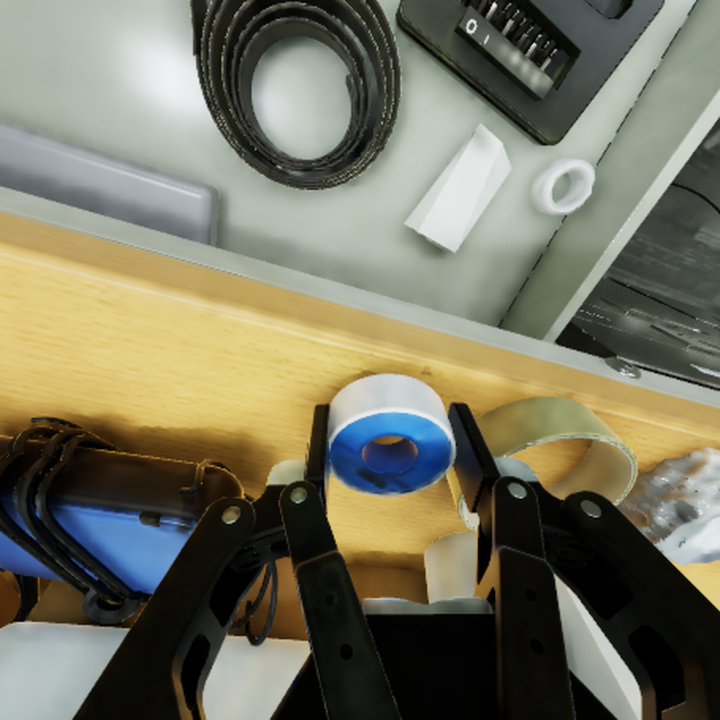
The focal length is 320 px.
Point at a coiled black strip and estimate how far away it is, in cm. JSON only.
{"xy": [260, 22], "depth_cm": 17.8}
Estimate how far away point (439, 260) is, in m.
0.27
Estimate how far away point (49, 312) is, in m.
0.13
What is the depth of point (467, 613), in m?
0.07
